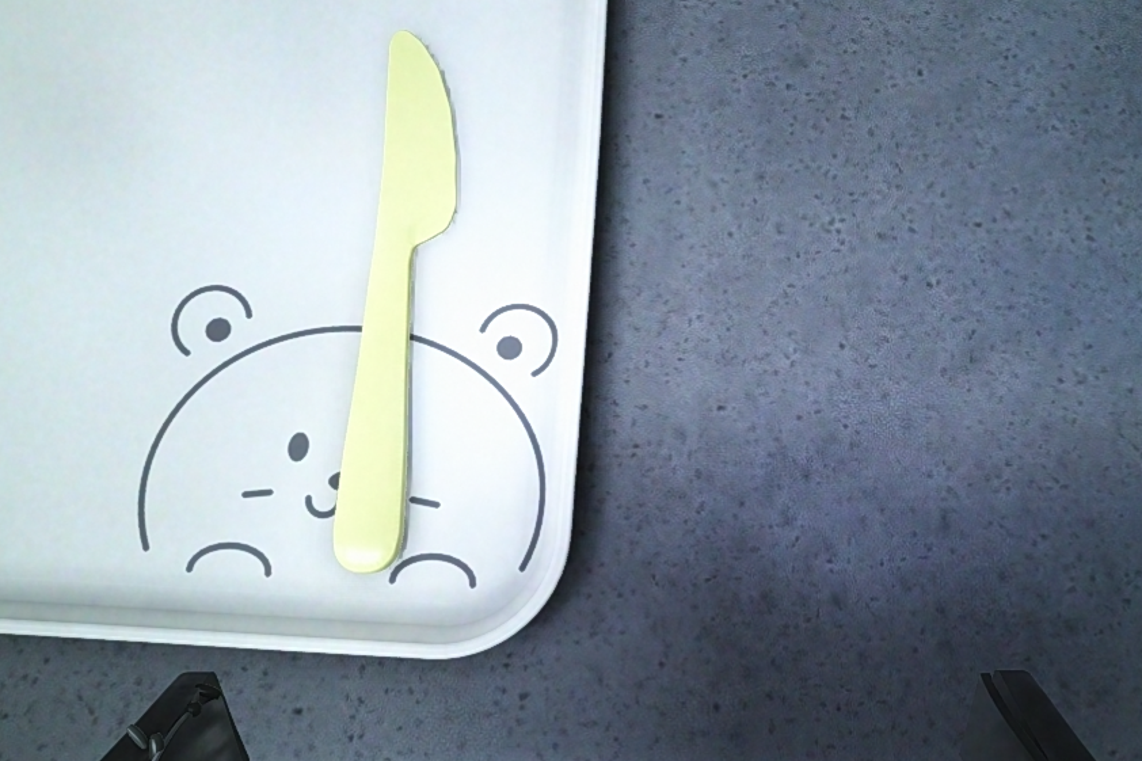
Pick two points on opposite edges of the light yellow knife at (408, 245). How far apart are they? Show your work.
Actual span ≈ 15.9 cm
Opposite edges: (370, 573), (431, 55)
Span in pixels = √((431 − 370)² + (573 − 55)²) = 522 px
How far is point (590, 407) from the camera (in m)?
0.258
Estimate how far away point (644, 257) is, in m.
0.268
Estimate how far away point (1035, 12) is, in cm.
28.6
